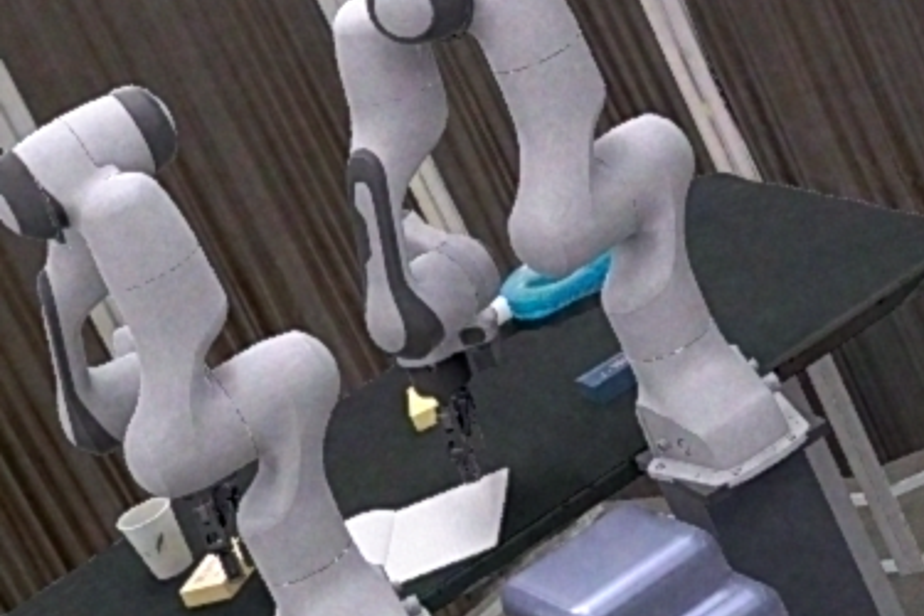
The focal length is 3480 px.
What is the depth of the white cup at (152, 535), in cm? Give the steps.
Real size ≈ 10.4 cm
Endpoints: (140, 505), (169, 576)
Size in the image = √((169 - 140)² + (576 - 505)²) = 77 px
Distance from the camera = focal length × real size / size in the image = 3480 × 10.4 / 77 = 470.0 cm
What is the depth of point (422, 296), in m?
4.030
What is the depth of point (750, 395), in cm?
401.9
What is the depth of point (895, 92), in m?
5.008
